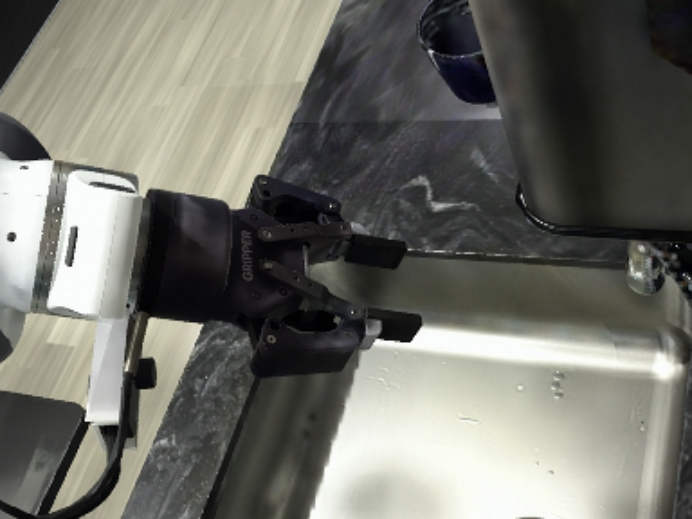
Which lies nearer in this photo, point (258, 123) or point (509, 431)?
point (509, 431)

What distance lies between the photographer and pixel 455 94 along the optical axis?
0.987 m

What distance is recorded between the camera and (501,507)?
33.72 inches

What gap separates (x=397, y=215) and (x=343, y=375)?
0.200 metres

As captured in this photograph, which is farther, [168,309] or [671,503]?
[671,503]

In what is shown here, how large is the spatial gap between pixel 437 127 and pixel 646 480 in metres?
0.425

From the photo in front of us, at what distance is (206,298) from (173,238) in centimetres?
3.8

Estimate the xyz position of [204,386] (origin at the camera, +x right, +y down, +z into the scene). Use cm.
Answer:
(-14.4, 12.9, 87.8)

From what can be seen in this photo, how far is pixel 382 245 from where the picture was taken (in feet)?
1.830

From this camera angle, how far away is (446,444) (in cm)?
91.0

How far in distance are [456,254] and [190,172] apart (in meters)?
1.663

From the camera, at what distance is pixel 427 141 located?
970mm

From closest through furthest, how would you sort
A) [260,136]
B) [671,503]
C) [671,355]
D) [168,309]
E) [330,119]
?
[168,309], [671,503], [671,355], [330,119], [260,136]

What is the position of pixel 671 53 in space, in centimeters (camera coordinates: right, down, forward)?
(12.2, -7.8, 33.3)

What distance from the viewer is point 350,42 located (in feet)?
3.663

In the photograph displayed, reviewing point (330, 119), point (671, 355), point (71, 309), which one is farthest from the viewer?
point (330, 119)

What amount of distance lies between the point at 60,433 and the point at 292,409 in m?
0.249

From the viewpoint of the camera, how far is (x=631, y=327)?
884 millimetres

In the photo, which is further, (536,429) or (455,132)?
(455,132)

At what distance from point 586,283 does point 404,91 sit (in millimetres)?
328

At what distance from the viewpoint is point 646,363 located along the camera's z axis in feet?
2.902

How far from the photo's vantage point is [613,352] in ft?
2.951

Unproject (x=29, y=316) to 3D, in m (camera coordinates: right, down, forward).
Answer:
(-0.851, 0.153, 2.306)
